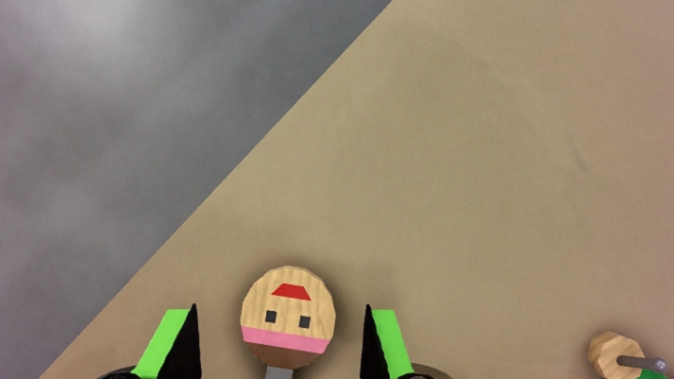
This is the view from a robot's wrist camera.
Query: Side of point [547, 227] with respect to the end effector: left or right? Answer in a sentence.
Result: With respect to the fingers, point [547, 227] is located on the right.
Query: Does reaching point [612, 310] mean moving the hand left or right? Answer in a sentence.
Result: In the photo, point [612, 310] is found to the right of the gripper.
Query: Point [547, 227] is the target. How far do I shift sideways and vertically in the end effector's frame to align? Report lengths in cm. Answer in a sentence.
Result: The alignment correction needed for point [547, 227] in the gripper frame is 10.4 cm to the right and 2.3 cm up.
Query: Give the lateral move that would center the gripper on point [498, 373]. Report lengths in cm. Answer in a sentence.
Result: Measured sideways from the fingers, the position of point [498, 373] is 8.4 cm to the right.
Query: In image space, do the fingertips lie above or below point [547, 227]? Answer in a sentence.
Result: In the image, the fingertips are below point [547, 227].
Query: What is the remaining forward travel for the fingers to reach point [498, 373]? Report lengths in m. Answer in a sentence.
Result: The gripper's remaining advance to be level with point [498, 373] is 0.033 m.
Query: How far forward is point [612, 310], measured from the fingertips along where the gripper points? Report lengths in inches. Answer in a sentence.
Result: The approach-axis offset between the TCP and point [612, 310] is 1.5 in.
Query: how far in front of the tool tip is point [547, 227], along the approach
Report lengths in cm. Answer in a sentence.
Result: Along the tool axis, point [547, 227] sits beyond the tool tip by 4.8 cm.
